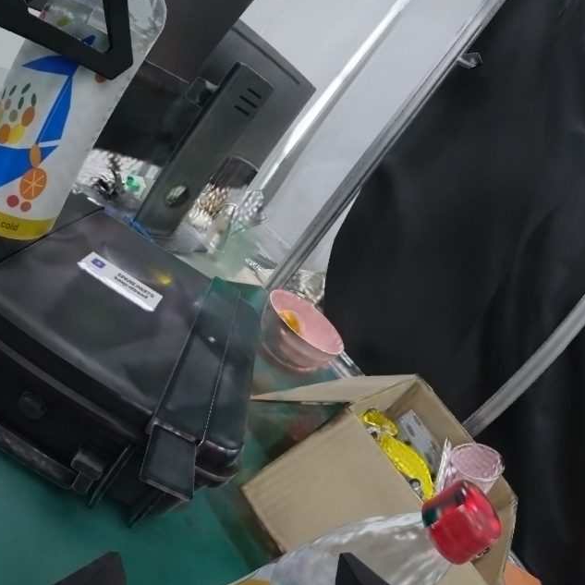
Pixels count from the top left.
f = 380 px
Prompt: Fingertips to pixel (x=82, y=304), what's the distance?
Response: That's about 19.5 cm.

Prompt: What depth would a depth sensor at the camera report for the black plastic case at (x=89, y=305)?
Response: The black plastic case sits about 23.9 cm away.

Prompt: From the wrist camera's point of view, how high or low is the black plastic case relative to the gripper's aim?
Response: I'd say 5.7 cm up.

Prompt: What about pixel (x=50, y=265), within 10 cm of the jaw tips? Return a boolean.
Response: False

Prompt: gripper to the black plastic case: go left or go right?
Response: Pretty sure it's left.

